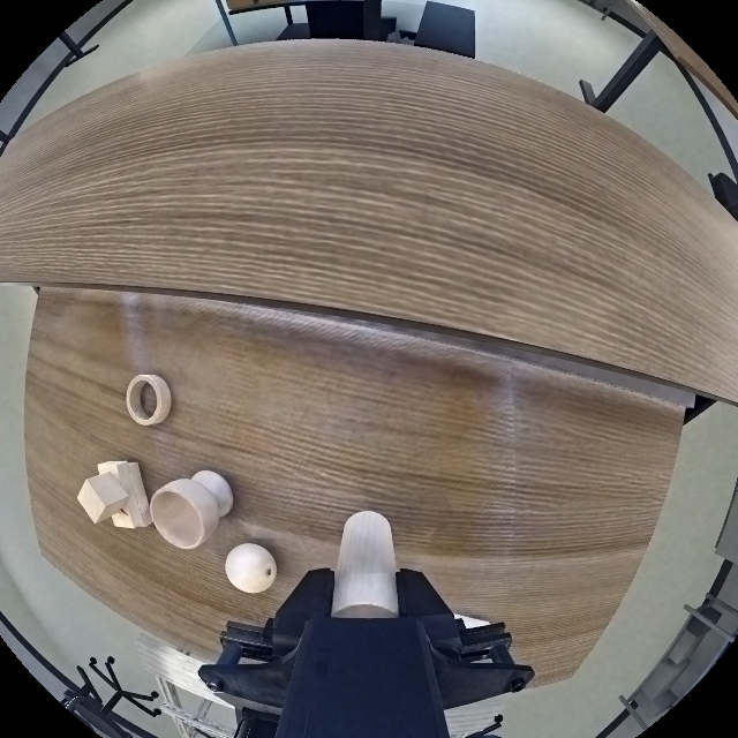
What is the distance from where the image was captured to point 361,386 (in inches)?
9.00

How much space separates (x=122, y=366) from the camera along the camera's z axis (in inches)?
9.02

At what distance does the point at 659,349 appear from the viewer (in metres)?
0.094

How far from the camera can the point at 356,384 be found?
0.750 feet

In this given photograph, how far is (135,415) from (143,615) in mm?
265

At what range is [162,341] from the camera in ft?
0.753

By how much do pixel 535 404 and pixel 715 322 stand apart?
0.507ft

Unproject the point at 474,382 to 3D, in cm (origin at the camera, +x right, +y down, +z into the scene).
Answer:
(8.0, 1.0, 22.8)

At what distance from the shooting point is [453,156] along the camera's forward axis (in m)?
0.096

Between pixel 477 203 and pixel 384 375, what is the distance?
0.150 m

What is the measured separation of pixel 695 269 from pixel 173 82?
0.306 m

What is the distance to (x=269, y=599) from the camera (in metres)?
0.223

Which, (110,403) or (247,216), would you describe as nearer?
(247,216)

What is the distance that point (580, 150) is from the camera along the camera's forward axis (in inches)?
3.81

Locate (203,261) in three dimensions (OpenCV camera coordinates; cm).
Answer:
(-5.8, -3.8, 9.5)

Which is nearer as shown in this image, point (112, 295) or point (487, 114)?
point (487, 114)

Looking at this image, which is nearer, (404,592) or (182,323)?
(404,592)
